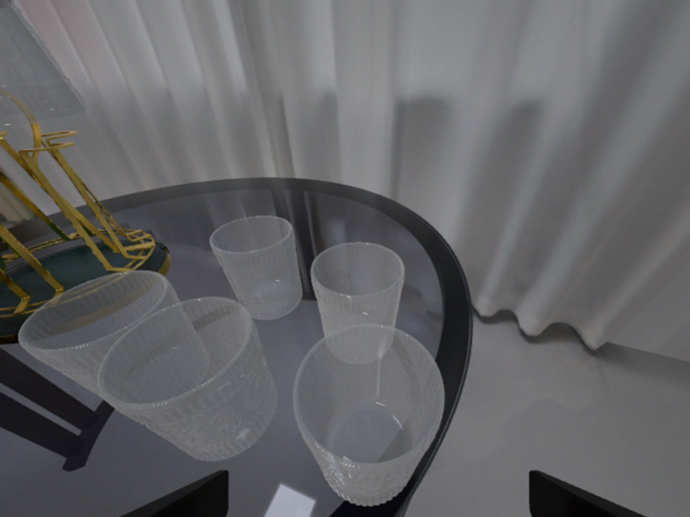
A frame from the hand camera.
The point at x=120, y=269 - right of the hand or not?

Nope.

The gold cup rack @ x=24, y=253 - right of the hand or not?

Nope.

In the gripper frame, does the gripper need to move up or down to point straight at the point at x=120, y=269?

Up.

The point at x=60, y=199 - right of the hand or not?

Nope.

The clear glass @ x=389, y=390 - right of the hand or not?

Yep.

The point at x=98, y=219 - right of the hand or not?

Nope.

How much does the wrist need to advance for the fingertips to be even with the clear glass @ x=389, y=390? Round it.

11 centimetres.

